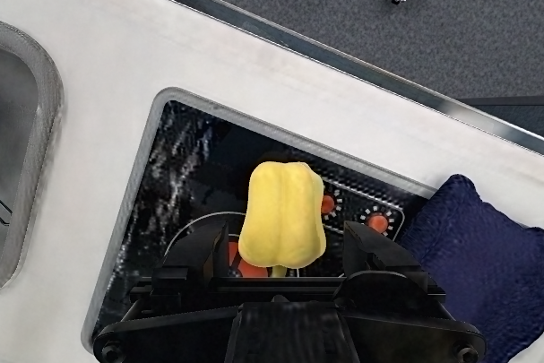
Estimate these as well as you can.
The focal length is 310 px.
**Question:** Which of the yellow bell pepper or the surface at x=330, y=126 is nearest the gripper's fingertips?
**Answer:** the yellow bell pepper

**Question:** How far would my fingertips travel in a straight line to get to the surface at x=315, y=262?
**Answer:** 70 mm

